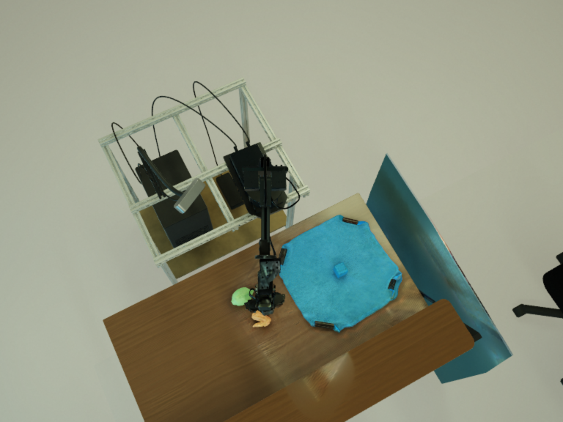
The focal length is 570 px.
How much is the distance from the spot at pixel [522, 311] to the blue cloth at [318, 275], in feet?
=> Approx. 3.6 feet.
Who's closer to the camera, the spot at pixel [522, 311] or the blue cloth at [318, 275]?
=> The blue cloth at [318, 275].
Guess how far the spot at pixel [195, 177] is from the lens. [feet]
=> Approx. 5.6 feet.
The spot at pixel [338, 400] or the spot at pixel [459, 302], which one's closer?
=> The spot at pixel [338, 400].
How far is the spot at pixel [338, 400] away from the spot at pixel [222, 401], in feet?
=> Approx. 1.0 feet.
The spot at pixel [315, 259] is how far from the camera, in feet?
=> Approx. 5.1 feet.
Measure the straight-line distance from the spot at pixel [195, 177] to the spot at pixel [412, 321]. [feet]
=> Approx. 2.5 feet.
